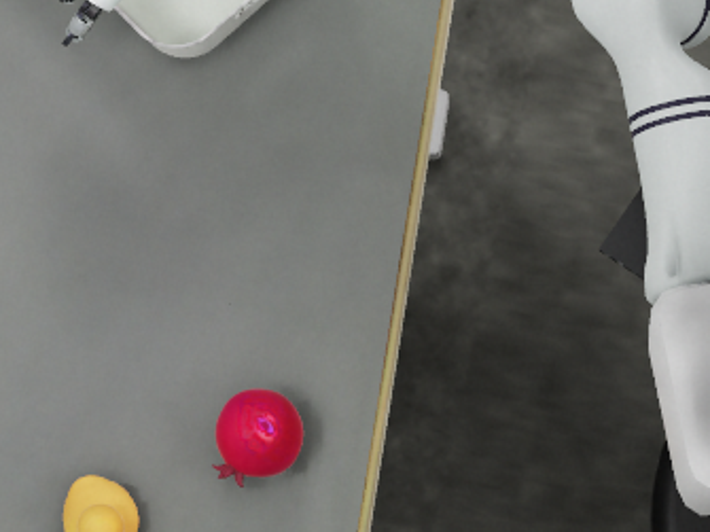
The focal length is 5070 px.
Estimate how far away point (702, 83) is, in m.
3.962
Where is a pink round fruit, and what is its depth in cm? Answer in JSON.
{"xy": [265, 427], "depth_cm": 431.0}
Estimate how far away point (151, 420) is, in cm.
439.4
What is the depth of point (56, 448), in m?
4.397
